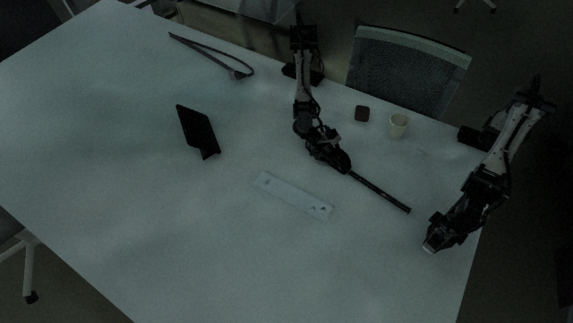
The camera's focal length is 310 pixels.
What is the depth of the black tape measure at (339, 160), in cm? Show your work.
True span ≈ 9.6 cm
Edges: (329, 152), (350, 169)
Span in pixels = √((350 − 329)² + (169 − 152)²) = 27 px
Depth = focal length × true span / span in pixels = 310 × 9.6 / 27 = 110.2 cm
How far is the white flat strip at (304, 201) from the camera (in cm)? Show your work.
True span ≈ 29.2 cm
Edges: (258, 177), (330, 214)
Span in pixels = √((330 − 258)² + (214 − 177)²) = 81 px
Depth = focal length × true span / span in pixels = 310 × 29.2 / 81 = 111.8 cm
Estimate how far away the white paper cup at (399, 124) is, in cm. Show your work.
True span ≈ 9.6 cm
Edges: (399, 113), (399, 137)
Span in pixels = 137 − 113 = 24 px
Depth = focal length × true span / span in pixels = 310 × 9.6 / 24 = 124.0 cm
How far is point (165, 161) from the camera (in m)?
1.216
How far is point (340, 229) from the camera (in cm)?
102.9
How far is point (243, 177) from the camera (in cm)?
116.1
